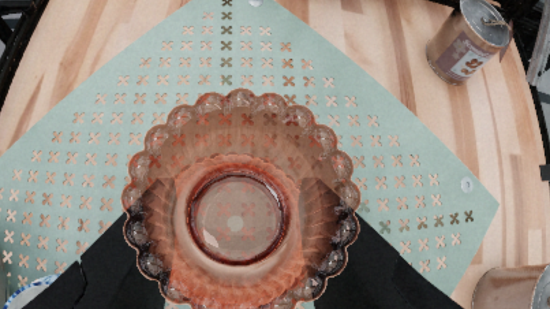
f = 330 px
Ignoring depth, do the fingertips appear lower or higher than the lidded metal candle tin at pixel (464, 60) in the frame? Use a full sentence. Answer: The fingertips are lower in the frame.
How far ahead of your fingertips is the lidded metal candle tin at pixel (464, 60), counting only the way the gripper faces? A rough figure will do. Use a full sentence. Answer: The gripper's remaining advance to be level with the lidded metal candle tin at pixel (464, 60) is 24 cm.
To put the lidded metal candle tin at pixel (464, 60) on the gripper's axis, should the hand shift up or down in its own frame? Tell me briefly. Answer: It's down in the gripper's frame.
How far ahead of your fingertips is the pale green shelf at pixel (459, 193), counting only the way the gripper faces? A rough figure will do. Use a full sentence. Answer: The gripper's remaining advance to be level with the pale green shelf at pixel (459, 193) is 5 cm.
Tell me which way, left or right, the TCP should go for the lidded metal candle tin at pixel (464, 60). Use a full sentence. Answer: The lateral correction needed for the lidded metal candle tin at pixel (464, 60) is to the right.
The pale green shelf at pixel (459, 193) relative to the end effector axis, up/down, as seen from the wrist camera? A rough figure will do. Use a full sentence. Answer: Relative to where the jaws point in the wrist view, the pale green shelf at pixel (459, 193) is 5 cm down.
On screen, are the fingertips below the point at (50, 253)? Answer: No.
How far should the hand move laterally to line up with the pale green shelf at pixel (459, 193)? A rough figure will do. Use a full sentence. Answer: I need to move sideways to line up with the pale green shelf at pixel (459, 193), and the move is 13 cm to the right.
